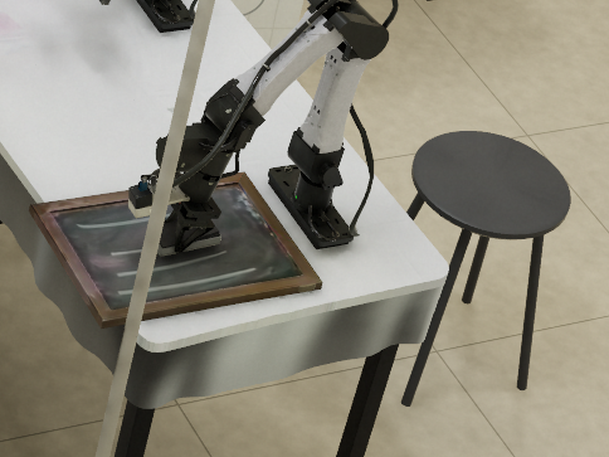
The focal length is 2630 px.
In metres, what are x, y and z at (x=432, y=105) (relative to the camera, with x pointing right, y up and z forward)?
(0.297, 0.286, 6.097)

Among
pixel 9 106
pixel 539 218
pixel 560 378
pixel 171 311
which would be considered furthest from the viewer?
pixel 560 378

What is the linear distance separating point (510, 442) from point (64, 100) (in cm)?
125.3

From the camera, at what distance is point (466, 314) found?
5534mm

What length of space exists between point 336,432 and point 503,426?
358 mm

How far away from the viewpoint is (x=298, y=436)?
202.20 inches

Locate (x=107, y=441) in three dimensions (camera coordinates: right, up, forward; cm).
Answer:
(-30.3, -32.7, 404.6)

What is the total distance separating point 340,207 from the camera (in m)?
4.50

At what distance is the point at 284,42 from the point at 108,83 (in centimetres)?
57.0

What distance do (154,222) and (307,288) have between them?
579mm

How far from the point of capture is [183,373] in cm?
423.3

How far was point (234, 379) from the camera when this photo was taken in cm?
431.9

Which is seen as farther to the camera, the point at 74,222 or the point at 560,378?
the point at 560,378

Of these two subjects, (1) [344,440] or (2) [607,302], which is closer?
(1) [344,440]

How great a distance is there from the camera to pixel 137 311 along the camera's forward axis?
3881mm

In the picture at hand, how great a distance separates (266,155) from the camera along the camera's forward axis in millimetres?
4572

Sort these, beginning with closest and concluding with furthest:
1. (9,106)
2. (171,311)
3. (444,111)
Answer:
(171,311) < (9,106) < (444,111)

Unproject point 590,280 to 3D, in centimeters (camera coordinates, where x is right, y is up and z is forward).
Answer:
(62.3, -11.2, 571.4)

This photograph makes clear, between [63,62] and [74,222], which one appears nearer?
[74,222]

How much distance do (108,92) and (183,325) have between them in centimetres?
60.5

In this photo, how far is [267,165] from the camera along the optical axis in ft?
14.93

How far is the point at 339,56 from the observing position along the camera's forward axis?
4.23 meters

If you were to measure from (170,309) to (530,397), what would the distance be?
1.39m
